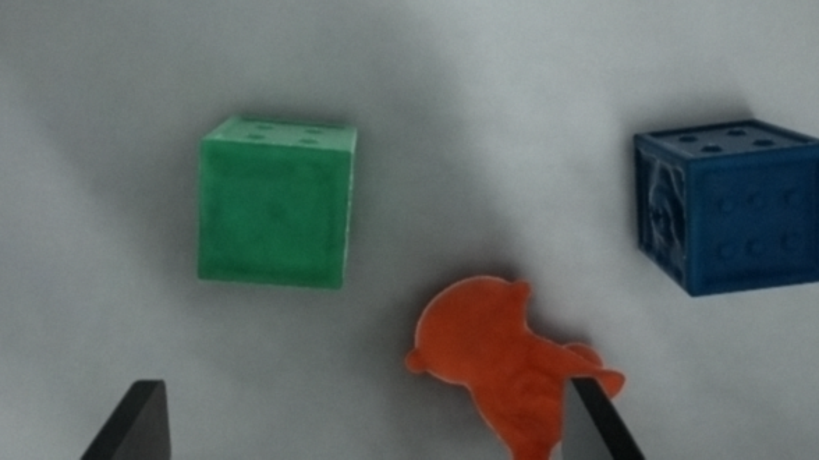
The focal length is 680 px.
What would it take, sideways and vertically, for the arm to point at the green block seen at (272, 173)?
1) right 4 centimeters, up 3 centimeters
2) left 4 centimeters, down 3 centimeters
3) right 4 centimeters, down 3 centimeters
4) left 4 centimeters, up 3 centimeters
-> 4
Tool frame: the spot at pixel (807, 13)'s up/down offset from the tool axis?
1) up 9 centimeters
2) down 9 centimeters
-> 1
what sideways move puts the gripper in line with the orange toy seen at (499, 379)?
1) left 5 centimeters
2) right 5 centimeters
-> 2
Give me the fingertip distance to the navy blue block seen at (727, 237).
1) 31 centimeters
2) 16 centimeters
3) 59 centimeters
-> 2
How far should the end effector advance along its axis to be level with the spot at pixel (807, 13)?
1) 47 centimeters
2) 15 centimeters
3) 26 centimeters
-> 2
If we only count the gripper's forward direction, how far is the green block seen at (272, 173) from the fingertips?
1) 6 centimeters
2) 15 centimeters
3) 9 centimeters
-> 3
How far away along the pointing direction is the orange toy seen at (499, 379) from the gripper fingertips?
1) 7 centimeters
2) 5 centimeters
3) 12 centimeters
-> 3
